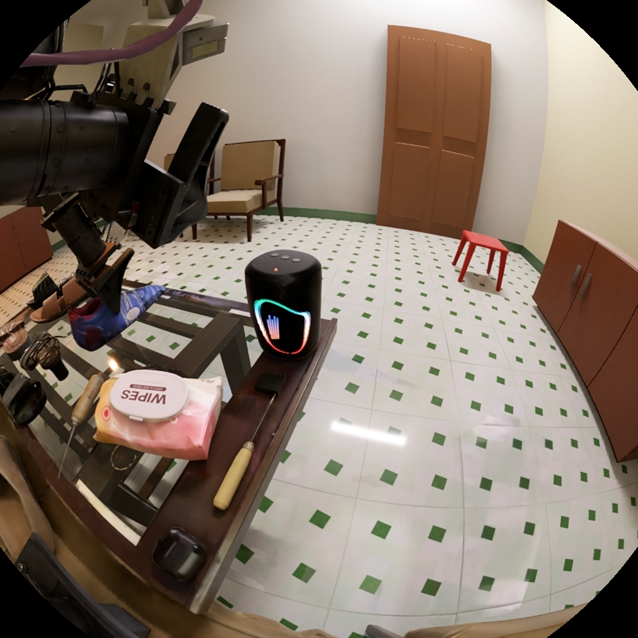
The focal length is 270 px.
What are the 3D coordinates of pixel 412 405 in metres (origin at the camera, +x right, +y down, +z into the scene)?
(0.307, 0.286, 0.823)

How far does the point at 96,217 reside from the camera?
11.88 inches

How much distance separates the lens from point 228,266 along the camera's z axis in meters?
1.671

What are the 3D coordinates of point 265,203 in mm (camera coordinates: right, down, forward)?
(-446, -968, 2093)

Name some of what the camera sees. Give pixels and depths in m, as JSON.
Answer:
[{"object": "wooden handled awl", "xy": [76, 415], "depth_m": 0.240}, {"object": "black rounded cylinder", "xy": [279, 320], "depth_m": 0.323}, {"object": "blue shoe", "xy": [92, 328], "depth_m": 0.353}, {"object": "small square black block", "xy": [274, 386], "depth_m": 0.327}, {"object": "brown slide sandal", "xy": [76, 293], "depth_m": 0.465}, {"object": "small black case", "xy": [178, 555], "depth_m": 0.141}]

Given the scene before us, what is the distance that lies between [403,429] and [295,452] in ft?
1.088

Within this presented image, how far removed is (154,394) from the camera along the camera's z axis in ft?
0.780

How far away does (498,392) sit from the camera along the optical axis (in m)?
0.846

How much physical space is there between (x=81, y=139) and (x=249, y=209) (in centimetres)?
204.8

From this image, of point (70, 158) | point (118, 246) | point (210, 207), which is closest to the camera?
point (70, 158)

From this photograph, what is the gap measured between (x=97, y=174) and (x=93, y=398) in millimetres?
320

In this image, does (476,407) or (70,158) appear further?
(476,407)

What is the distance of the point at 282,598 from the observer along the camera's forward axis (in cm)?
35.7

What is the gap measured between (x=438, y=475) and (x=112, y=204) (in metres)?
0.846

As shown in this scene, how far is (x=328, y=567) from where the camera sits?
1.401ft

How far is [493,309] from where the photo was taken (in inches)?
52.22

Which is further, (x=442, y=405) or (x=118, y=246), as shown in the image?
(x=442, y=405)

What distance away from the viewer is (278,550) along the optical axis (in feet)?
1.503
